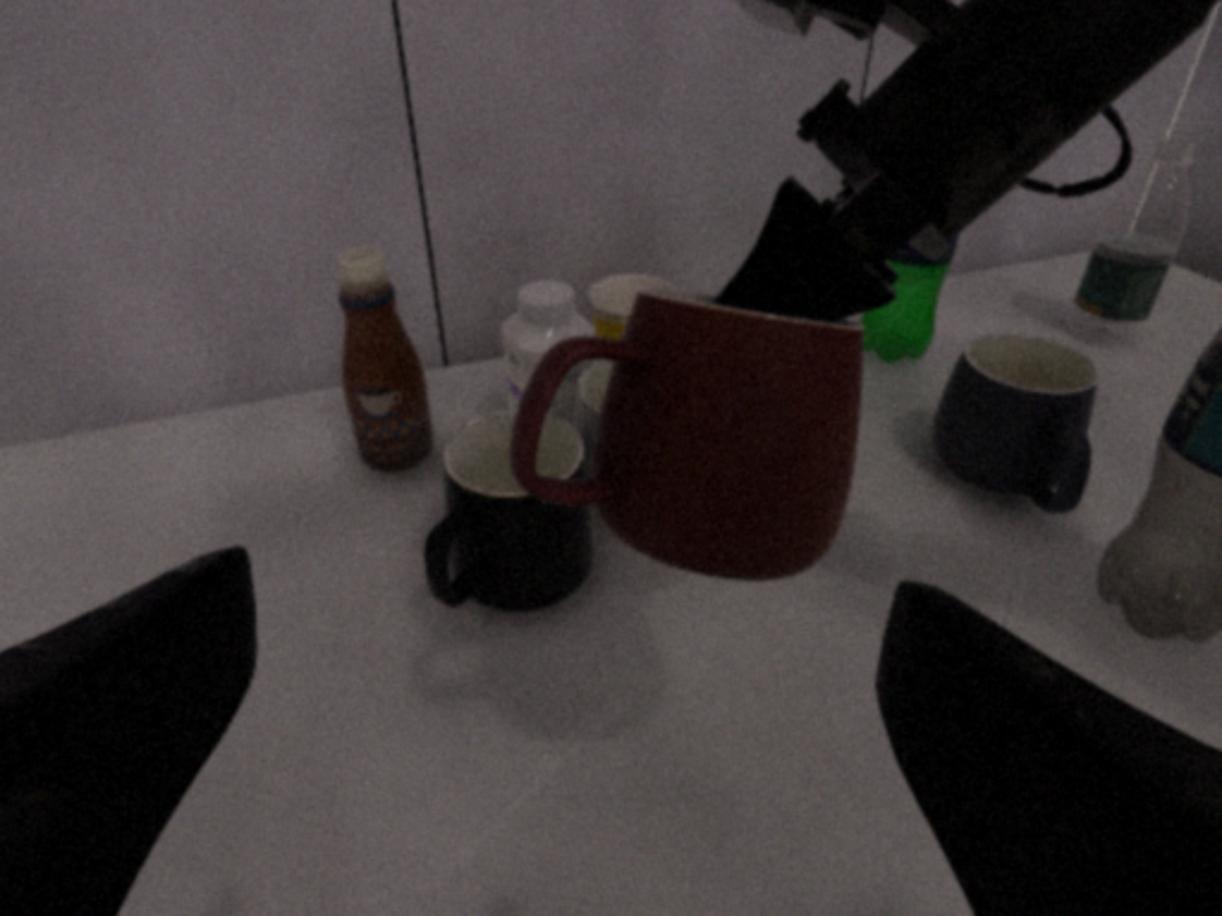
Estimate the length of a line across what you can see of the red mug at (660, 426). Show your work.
Actual size ≈ 11.1 cm
Opposite edges: (519, 401), (855, 462)
Size in pixels = √((855 - 519)² + (462 - 401)²) = 341 px
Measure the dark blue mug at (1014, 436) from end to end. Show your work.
Actual size ≈ 11.5 cm
Opposite edges: (996, 492), (1047, 339)
Size in pixels = √((1047 - 996)² + (492 - 339)²) = 161 px
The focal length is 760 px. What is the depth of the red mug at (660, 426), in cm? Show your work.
Distance from the camera = focal length × actual size / size in pixels = 760 × 11.1 / 341 = 24.7 cm
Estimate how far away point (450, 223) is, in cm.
63.2
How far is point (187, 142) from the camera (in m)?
0.542
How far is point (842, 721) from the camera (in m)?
0.387
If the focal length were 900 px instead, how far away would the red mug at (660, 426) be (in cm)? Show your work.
Distance from the camera = focal length × actual size / size in pixels = 900 × 11.1 / 341 = 29.3 cm
